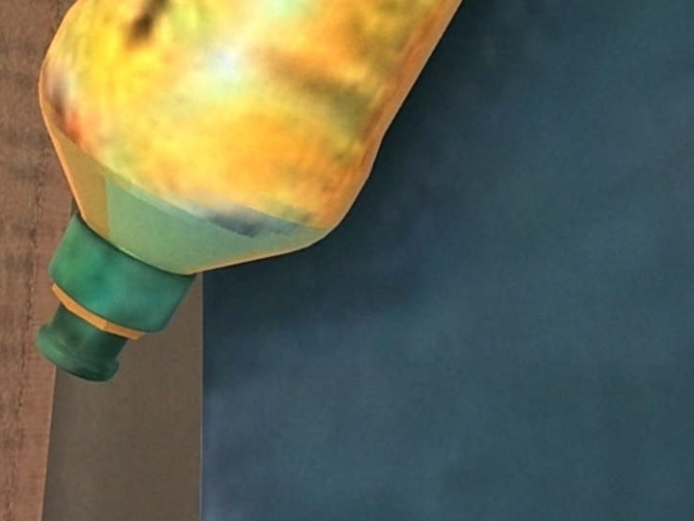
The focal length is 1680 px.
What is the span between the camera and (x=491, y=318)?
0.309 metres

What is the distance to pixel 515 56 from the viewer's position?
12.22 inches

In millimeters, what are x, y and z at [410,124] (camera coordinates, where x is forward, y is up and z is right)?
(320, 26, 12)

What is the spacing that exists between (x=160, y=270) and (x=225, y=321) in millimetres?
38

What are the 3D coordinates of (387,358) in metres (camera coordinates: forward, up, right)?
(0.319, -0.018, 0.008)

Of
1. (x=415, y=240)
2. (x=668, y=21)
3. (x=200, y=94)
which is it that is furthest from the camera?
(x=415, y=240)

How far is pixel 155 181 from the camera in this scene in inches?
10.96

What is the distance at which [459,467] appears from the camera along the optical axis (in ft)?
1.019

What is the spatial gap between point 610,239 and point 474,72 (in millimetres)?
42

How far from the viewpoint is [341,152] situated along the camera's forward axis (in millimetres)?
287

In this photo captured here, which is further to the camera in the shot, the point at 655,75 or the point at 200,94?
the point at 655,75

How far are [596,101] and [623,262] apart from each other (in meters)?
0.029

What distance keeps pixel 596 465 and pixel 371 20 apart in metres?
0.088

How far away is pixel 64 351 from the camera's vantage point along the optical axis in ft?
1.010

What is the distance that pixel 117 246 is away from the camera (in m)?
0.299

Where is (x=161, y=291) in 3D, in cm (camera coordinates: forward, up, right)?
(30.3, -0.6, -3.3)

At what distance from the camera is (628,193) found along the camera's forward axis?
0.298 meters

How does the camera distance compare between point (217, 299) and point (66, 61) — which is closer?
point (66, 61)

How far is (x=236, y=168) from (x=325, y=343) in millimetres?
59

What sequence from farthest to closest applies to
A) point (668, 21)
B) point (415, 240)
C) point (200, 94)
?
1. point (415, 240)
2. point (668, 21)
3. point (200, 94)

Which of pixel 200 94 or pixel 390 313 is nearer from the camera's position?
pixel 200 94

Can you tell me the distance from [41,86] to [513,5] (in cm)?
8.8

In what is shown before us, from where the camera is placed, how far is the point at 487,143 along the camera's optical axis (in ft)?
1.024
